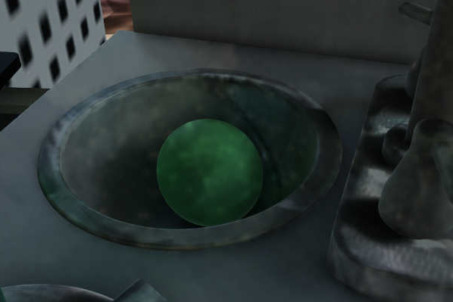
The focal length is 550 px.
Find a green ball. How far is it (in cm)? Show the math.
Pixel: (220, 169)
Opposite edges: (158, 183), (261, 160)
Size in the image = sqrt((261 - 158)^2 + (183 - 160)^2) = 106 px
Real size ≈ 6.1 cm
Depth = focal length * real size / size in the image = 550 * 6.1 / 106 = 31.7 cm
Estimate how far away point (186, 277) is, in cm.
23.1
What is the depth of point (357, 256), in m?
0.211
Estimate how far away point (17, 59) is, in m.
1.089
